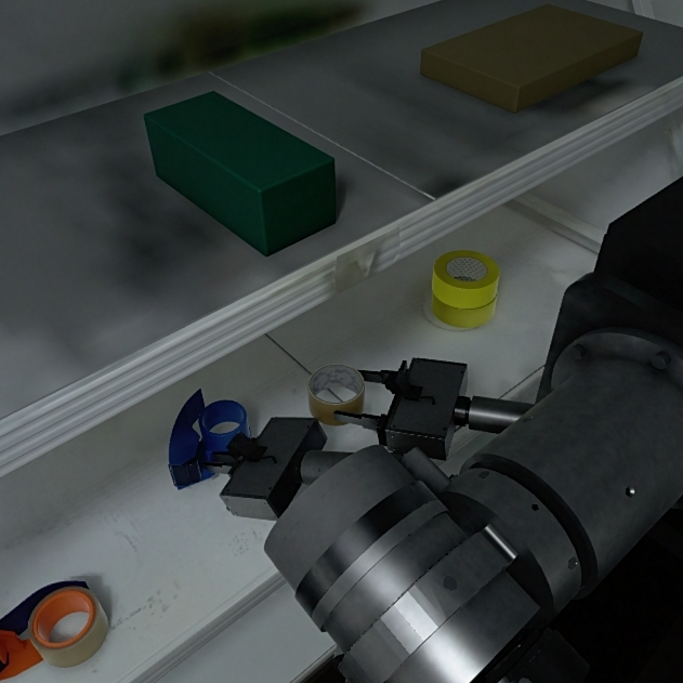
Where along the depth axis is the green rectangular block at [214, 152], counting from the camera? Answer: 71.6 cm.
Depth estimate for the tan tape roll at [332, 371], please. Answer: 107.4 cm.
What is the distance between the camera and the large yellow tape roll at [456, 297]? Answer: 130.9 cm.
Depth reading at the flat brown block at [524, 57]? Answer: 99.2 cm.
